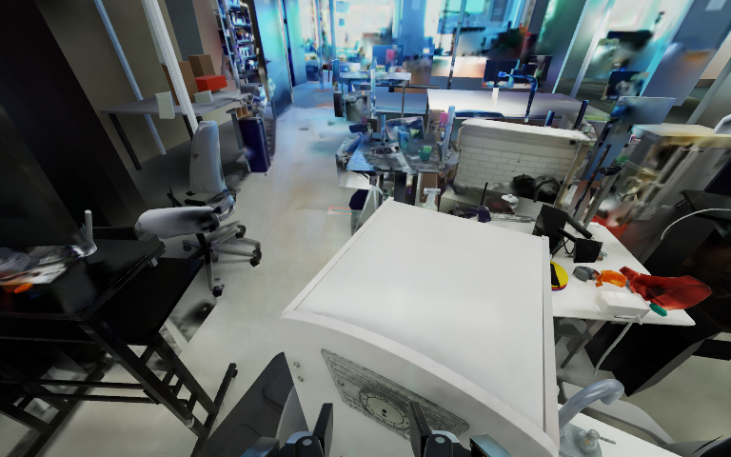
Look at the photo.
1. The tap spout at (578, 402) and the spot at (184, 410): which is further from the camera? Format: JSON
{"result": "spot at (184, 410)"}
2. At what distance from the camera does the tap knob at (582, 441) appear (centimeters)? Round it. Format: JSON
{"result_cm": 48}
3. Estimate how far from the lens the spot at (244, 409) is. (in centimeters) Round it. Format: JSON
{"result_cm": 109}
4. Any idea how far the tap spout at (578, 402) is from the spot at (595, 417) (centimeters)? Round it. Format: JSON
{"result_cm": 133}
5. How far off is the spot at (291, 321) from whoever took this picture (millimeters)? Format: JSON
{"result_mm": 258}
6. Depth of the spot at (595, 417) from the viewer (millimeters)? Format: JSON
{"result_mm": 1329}
